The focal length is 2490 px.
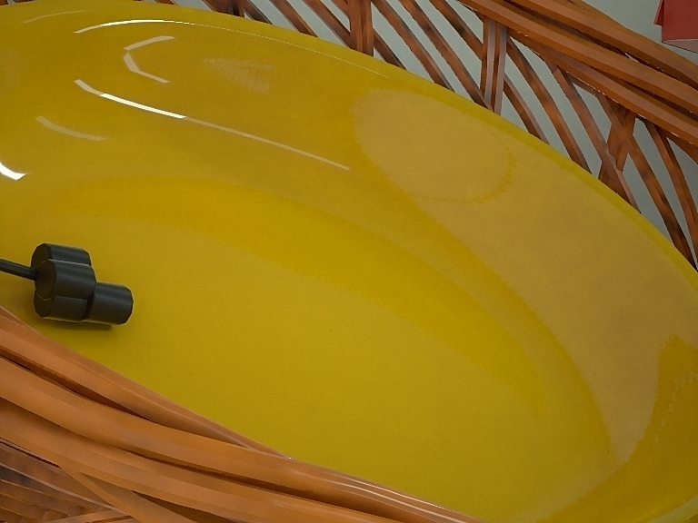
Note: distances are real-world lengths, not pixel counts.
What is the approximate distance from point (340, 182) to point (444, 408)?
0.277 feet

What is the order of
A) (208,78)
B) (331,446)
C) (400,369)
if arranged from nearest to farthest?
(331,446)
(400,369)
(208,78)

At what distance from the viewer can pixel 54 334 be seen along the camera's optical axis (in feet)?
1.658

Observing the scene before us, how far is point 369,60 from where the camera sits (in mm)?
605

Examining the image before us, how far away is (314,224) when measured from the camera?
58.3 cm

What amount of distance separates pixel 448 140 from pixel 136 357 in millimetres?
125

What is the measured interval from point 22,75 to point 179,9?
4.9 cm

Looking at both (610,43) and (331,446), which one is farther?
(610,43)

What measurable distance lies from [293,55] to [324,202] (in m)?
0.037

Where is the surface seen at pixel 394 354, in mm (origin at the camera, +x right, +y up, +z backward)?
(10, -20, -546)

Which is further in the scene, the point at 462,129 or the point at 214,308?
the point at 462,129

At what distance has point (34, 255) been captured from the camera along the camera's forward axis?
51.0 centimetres

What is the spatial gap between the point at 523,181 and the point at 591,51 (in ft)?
0.134

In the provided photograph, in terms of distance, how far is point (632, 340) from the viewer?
0.566 m

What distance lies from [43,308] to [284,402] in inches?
2.10

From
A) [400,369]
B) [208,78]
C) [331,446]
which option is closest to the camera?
[331,446]

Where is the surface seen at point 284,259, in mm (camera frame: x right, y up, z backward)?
(-15, 1, -564)

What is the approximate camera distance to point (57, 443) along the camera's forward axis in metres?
0.369

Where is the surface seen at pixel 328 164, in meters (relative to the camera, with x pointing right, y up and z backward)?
(-0.005, 0.023, -0.600)

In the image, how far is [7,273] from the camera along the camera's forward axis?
518mm

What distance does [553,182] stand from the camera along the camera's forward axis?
0.593 meters

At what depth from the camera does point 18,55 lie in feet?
1.836
